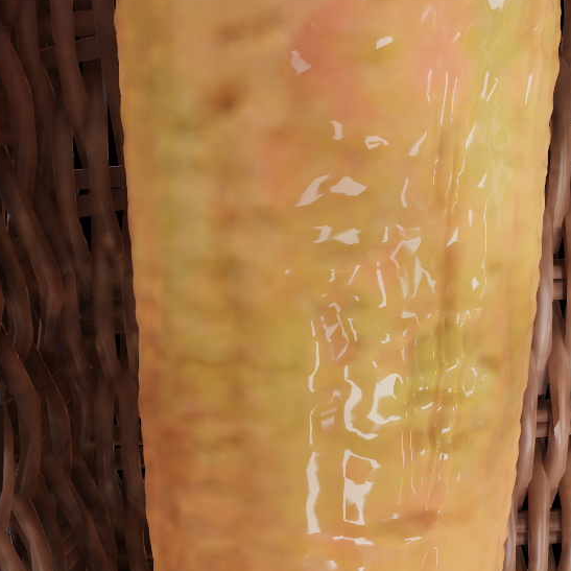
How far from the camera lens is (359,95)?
6.1 cm

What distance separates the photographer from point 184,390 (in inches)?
2.89

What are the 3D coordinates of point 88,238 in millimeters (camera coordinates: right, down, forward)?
(-33, -8, 128)

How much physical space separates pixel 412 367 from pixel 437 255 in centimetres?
1.0

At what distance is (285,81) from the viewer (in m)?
0.06

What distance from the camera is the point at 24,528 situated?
11.1 cm

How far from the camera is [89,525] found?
121 millimetres

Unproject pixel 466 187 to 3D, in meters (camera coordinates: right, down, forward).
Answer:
(0.016, -0.009, 0.066)

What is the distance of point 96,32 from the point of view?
0.355 ft

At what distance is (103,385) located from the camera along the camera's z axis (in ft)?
0.40

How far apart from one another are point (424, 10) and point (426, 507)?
0.05m

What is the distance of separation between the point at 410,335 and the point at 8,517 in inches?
2.89

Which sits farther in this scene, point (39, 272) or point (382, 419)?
point (39, 272)

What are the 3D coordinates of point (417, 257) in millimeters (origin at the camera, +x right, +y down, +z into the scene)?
(11, -2, 65)

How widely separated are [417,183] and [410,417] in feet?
0.07

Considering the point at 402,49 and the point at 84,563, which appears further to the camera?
the point at 84,563

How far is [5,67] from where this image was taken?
0.346ft

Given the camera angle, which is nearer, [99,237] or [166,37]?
[166,37]

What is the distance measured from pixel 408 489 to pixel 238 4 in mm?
46

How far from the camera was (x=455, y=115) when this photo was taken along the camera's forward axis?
0.06m
